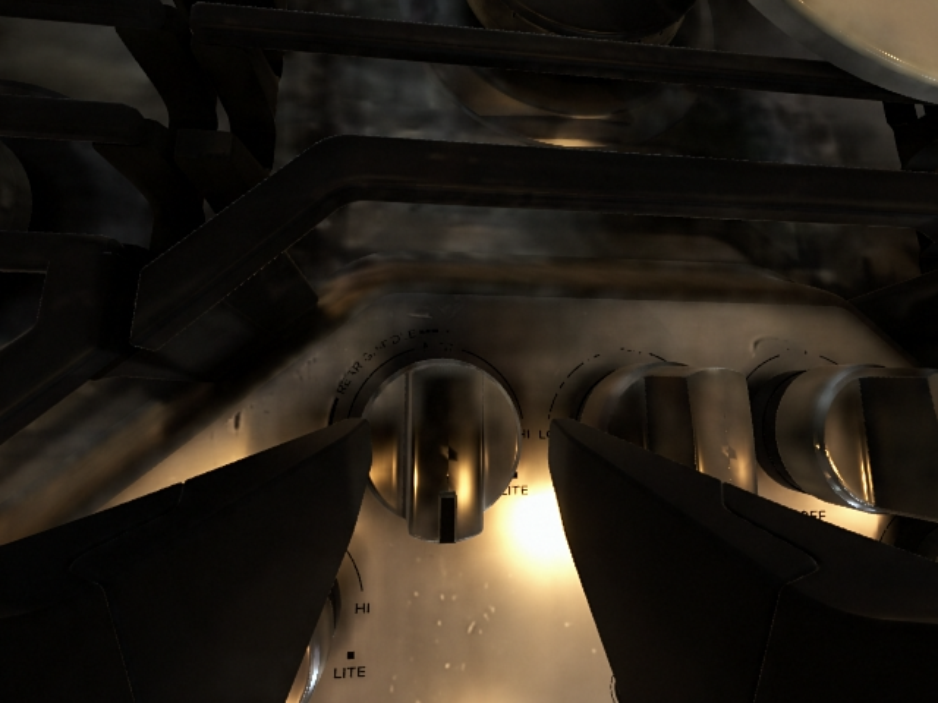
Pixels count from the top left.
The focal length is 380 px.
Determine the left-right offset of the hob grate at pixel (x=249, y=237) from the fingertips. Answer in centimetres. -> For the hob grate at pixel (x=249, y=237): 5.0 cm left.
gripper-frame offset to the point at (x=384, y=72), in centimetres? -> Using the gripper's own axes, the move from the fingertips to the point at (x=384, y=72) is 3.7 cm left, 12.2 cm up and 13.0 cm forward.
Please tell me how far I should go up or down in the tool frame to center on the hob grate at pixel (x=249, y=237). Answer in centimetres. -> The up/down offset of the hob grate at pixel (x=249, y=237) from the tool axis, in the end effector's frame, is 4.2 cm up.
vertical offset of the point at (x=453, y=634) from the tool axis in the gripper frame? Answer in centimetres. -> For the arm to point straight at the point at (x=453, y=634), its up/down shift in the end effector's frame is 7.0 cm down.
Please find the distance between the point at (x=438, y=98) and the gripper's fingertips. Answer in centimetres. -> It's 16.8 cm.
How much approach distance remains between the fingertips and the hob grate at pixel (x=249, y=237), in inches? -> 0.9 in ahead.
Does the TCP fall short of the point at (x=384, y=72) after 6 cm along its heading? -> yep
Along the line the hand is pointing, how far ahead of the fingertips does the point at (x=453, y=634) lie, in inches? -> 0.7 in from the fingertips.
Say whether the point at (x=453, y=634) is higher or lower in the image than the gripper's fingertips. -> The point at (x=453, y=634) is lower in the image.
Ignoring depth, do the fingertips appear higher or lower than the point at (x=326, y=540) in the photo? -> In the photo, the fingertips appear higher than the point at (x=326, y=540).
